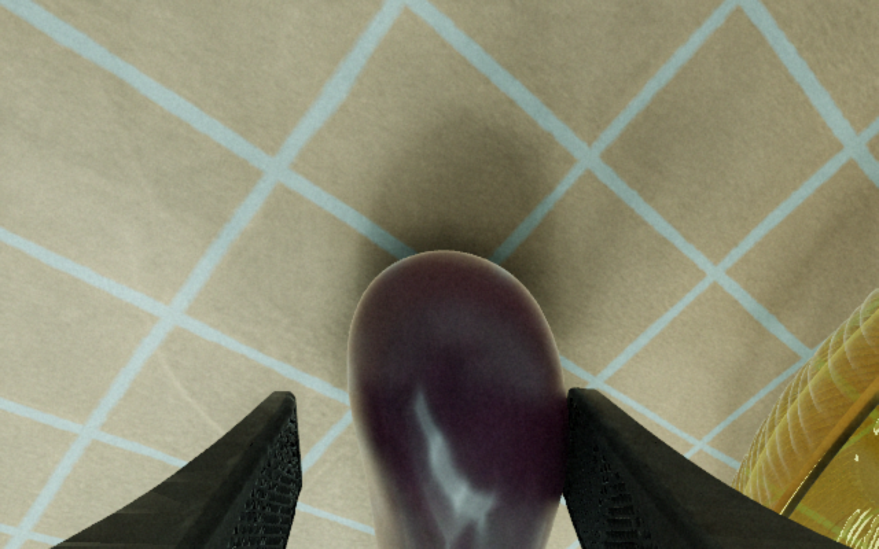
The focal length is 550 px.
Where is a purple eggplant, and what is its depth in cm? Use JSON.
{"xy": [500, 471], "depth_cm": 9.3}
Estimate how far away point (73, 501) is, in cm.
13.6
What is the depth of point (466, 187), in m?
0.112
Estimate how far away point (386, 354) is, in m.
0.090
